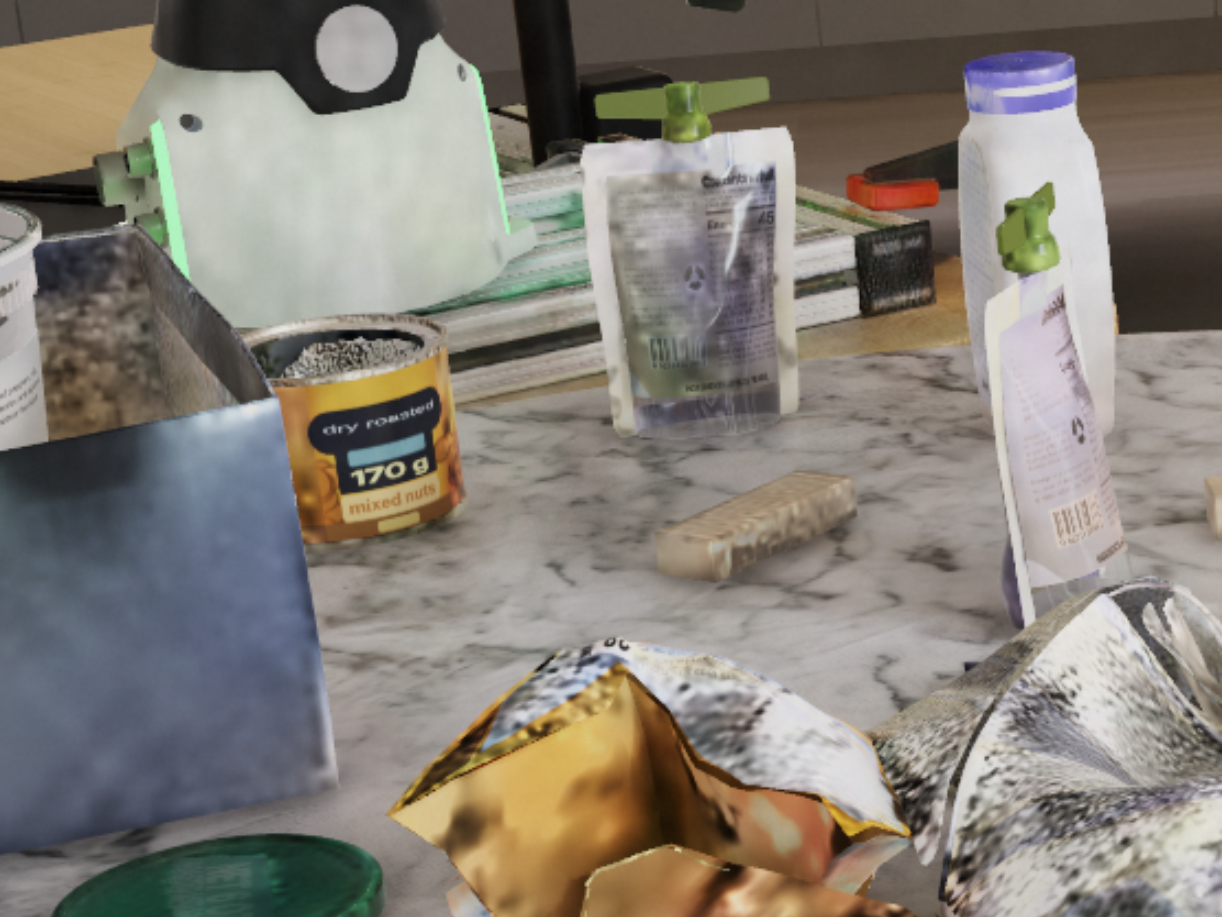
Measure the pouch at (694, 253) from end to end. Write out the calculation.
Real span ≈ 10.8 cm
Edges: (685, 143), (711, 437)
Apparent span = √((711 - 685)² + (437 - 143)²) = 295 px
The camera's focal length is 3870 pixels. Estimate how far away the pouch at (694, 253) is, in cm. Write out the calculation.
Depth = focal length × real span / apparent span = 3870 × 10.8 / 295 = 141.7 cm
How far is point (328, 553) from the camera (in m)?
1.342
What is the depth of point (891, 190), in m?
1.727
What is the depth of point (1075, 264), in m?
1.367
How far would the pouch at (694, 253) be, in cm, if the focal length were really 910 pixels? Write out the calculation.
Depth = focal length × real span / apparent span = 910 × 10.8 / 295 = 33.3 cm
